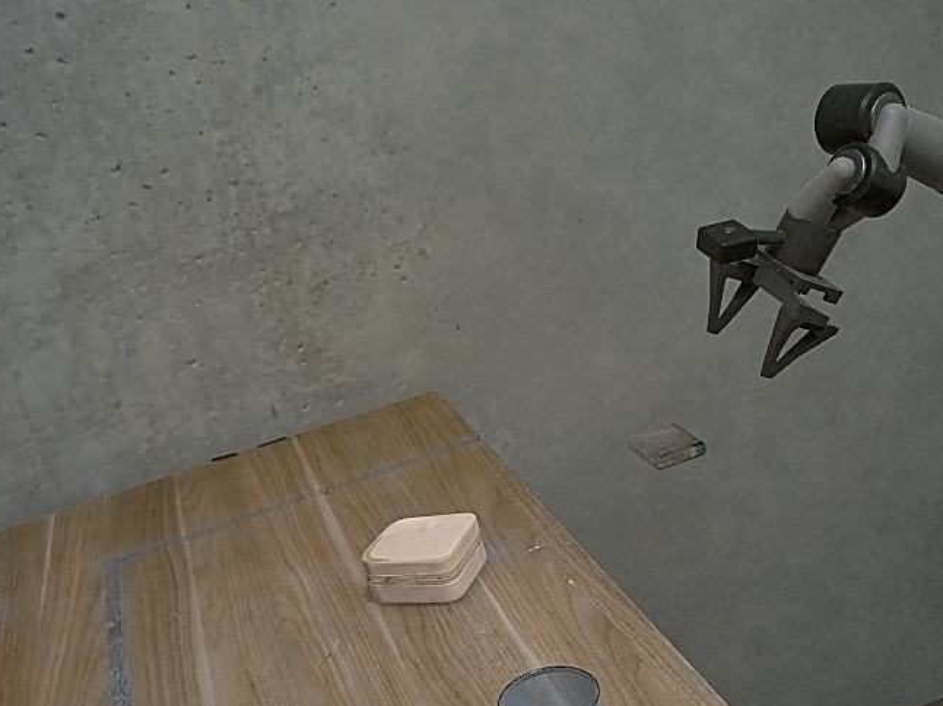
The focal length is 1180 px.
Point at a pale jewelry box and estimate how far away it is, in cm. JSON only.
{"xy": [428, 575], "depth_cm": 114.2}
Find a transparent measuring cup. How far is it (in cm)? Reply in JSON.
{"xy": [555, 697], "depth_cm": 86.2}
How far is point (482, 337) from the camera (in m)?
1.69
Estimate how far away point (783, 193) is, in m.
1.73
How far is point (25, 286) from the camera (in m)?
1.51
